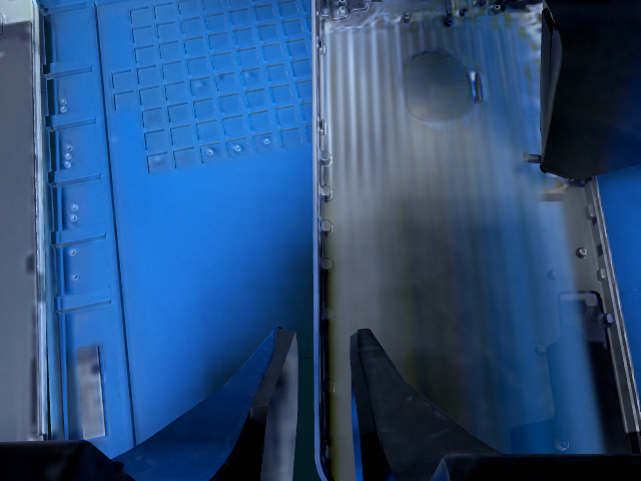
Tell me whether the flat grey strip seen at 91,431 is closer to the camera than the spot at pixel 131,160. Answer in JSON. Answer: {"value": true}
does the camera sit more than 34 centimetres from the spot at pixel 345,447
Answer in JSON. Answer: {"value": false}
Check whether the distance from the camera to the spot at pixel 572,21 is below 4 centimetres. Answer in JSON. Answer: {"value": false}
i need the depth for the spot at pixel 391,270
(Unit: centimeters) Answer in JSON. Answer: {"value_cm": 17.2}
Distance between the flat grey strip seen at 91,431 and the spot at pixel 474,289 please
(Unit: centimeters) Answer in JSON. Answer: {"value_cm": 10.3}
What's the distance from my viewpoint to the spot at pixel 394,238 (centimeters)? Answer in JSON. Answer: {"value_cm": 17.5}
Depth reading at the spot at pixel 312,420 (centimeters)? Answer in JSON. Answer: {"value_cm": 16.1}
